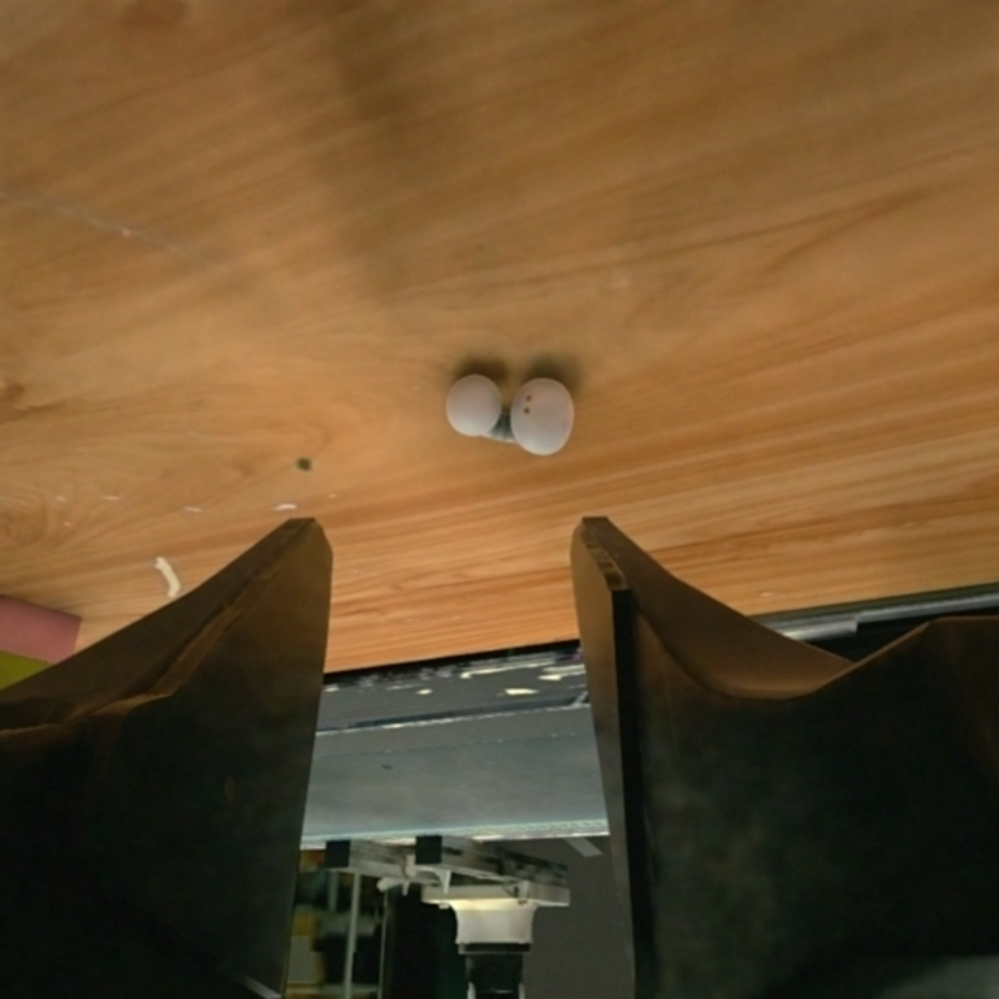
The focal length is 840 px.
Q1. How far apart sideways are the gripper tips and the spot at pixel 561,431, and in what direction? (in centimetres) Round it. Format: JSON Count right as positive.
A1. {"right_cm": 2}

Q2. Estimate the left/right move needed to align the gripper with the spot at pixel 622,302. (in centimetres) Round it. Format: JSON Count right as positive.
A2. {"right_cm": 3}

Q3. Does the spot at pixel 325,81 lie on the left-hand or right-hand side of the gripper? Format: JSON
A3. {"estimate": "left"}

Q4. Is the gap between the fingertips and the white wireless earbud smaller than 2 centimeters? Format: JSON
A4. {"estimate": false}

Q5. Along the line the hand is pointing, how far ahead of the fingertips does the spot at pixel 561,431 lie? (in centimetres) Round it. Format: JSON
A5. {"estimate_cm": 3}

